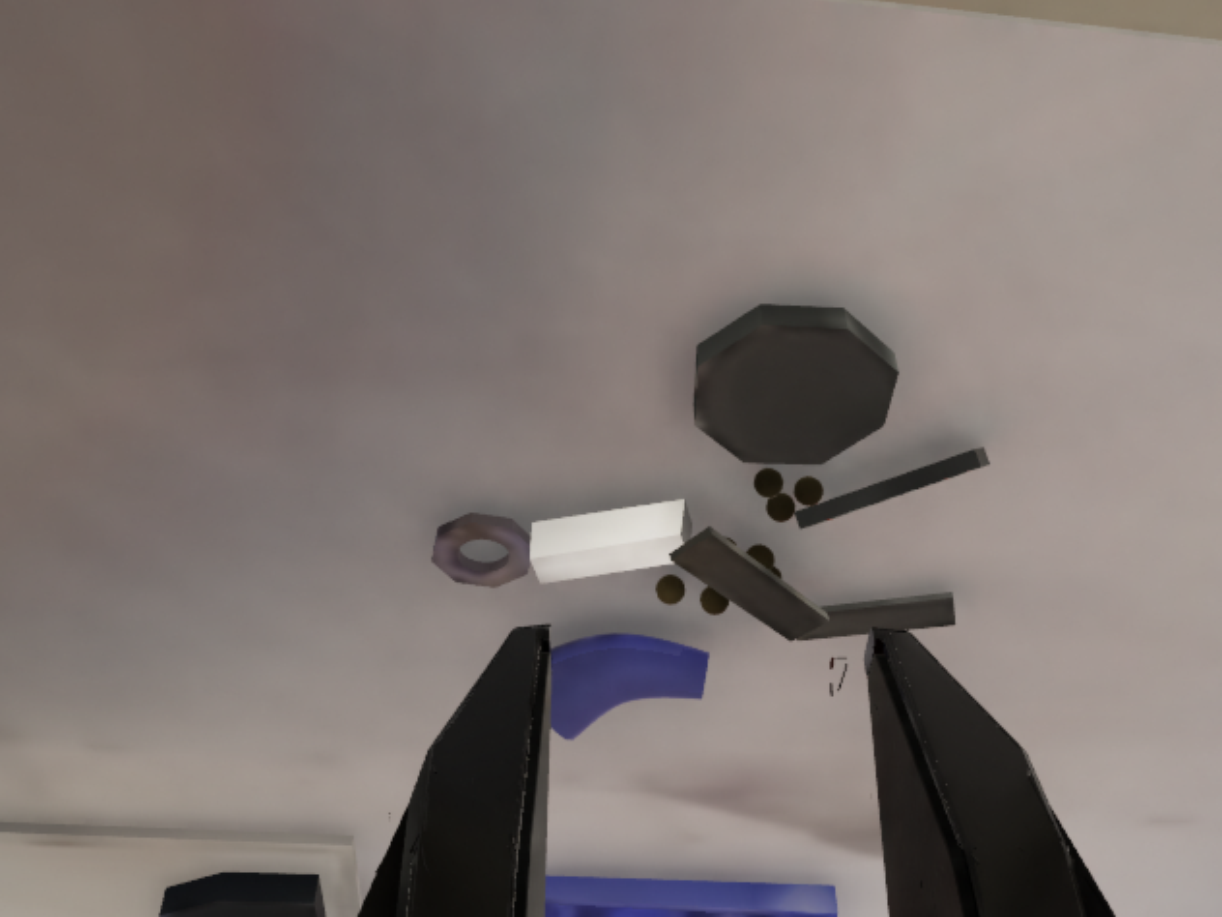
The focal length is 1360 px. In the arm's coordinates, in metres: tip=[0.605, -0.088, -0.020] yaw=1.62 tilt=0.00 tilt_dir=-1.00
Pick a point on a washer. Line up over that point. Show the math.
Washer: at (459, 531)
Where the gripper would land: (693, 408)
Gap right in the image ≈ -0.027 m
Gap up in the image ≈ -0.018 m
Image right, in the arm's axes = (cos(yaw), sin(yaw)) = (cos(1.62), sin(1.62)) = (-0.049, 0.999)
Image up, in the arm's axes = (-sin(yaw), cos(yaw)) = (-0.999, -0.049)
Move = gap right × image right + gap up × image up = -0.027 × (-0.049, 0.999) + (-0.018) × (-0.999, -0.049) = (0.019, -0.026) m
Target = tip + move = (0.605, -0.088) + (0.019, -0.026) = (0.624, -0.114) m
Distance to move = √(0.019² + (-0.026)²) = 0.032 m
Already lined up (within 0.02 m)? 0.032 ≥ 0.02, so no
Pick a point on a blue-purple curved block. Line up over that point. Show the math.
Blue-purple curved block: at (584, 680)
Where the gripper would land: (693, 408)
Gap right in the image ≈ -0.013 m
Gap up in the image ≈ -0.039 m
Image right, in the arm's axes = (cos(yaw), sin(yaw)) = (cos(1.62), sin(1.62)) = (-0.049, 0.999)
Image up, in the arm's axes = (-sin(yaw), cos(yaw)) = (-0.999, -0.049)
Move = gap right × image right + gap up × image up = -0.013 × (-0.049, 0.999) + (-0.039) × (-0.999, -0.049) = (0.040, -0.011) m
Target = tip + move = (0.605, -0.088) + (0.040, -0.011) = (0.645, -0.099) m
Distance to move = √(0.040² + (-0.011)²) = 0.041 m
Already lined up (within 0.02 m)? 0.041 ≥ 0.02, so no
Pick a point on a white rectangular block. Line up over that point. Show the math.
White rectangular block: at (613, 532)
Where the gripper would land: (693, 408)
Gap right in the image ≈ -0.009 m
Gap up in the image ≈ -0.017 m
Image right, in the arm's axes = (cos(yaw), sin(yaw)) = (cos(1.62), sin(1.62)) = (-0.049, 0.999)
Image up, in the arm's axes = (-sin(yaw), cos(yaw)) = (-0.999, -0.049)
Move = gap right × image right + gap up × image up = -0.009 × (-0.049, 0.999) + (-0.017) × (-0.999, -0.049) = (0.017, -0.008) m
Target = tip + move = (0.605, -0.088) + (0.017, -0.008) = (0.622, -0.096) m
Distance to move = √(0.017² + (-0.008)²) = 0.019 m
Already lined up (within 0.02 m)? 0.019 < 0.02, so yes
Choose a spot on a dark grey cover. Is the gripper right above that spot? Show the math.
Dark grey cover: at (811, 364)
Where the gripper would land: (693, 408)
Gap right in the image ≈ 0.011 m
Gap up in the image ≈ 0.010 m
Image right, in the arm's axes = (cos(yaw), sin(yaw)) = (cos(1.62), sin(1.62)) = (-0.049, 0.999)
Image up, in the arm's axes = (-sin(yaw), cos(yaw)) = (-0.999, -0.049)
Move = gap right × image right + gap up × image up = 0.011 × (-0.049, 0.999) + 0.010 × (-0.999, -0.049) = (-0.011, 0.010) m
Target = tip + move = (0.605, -0.088) + (-0.011, 0.010) = (0.594, -0.078) m
Distance to move = √((-0.011)² + 0.010²) = 0.015 m
Lined up (within 0.02 m)? 0.015 < 0.02, so yes
